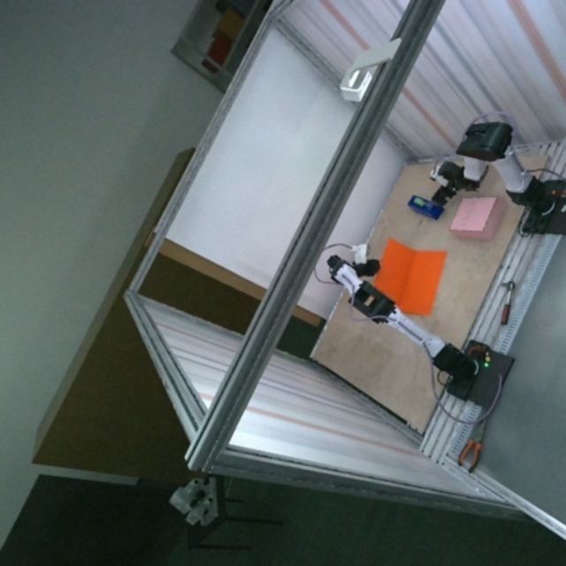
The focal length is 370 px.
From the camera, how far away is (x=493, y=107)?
1392 millimetres

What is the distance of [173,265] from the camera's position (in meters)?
3.060

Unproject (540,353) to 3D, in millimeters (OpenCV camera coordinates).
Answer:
(768, 210, 1107)

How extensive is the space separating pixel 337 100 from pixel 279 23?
0.411m

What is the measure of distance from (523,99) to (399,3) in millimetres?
546

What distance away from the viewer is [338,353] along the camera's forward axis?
176.3 centimetres

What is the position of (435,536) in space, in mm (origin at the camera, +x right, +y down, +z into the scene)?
(759, 1261, 1849)

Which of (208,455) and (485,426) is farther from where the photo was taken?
(485,426)

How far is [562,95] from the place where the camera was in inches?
47.34

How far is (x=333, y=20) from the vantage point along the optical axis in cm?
135.8

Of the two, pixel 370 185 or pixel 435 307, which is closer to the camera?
pixel 435 307

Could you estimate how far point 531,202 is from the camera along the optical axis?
1.210 metres

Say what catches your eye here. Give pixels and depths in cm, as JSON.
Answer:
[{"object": "pink box", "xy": [488, 217], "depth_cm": 135.0}]

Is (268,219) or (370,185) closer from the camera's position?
(268,219)

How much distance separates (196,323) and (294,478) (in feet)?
3.450

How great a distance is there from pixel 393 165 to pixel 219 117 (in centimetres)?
98.4

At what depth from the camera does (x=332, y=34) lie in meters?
1.422

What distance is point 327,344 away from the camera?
1.846 meters
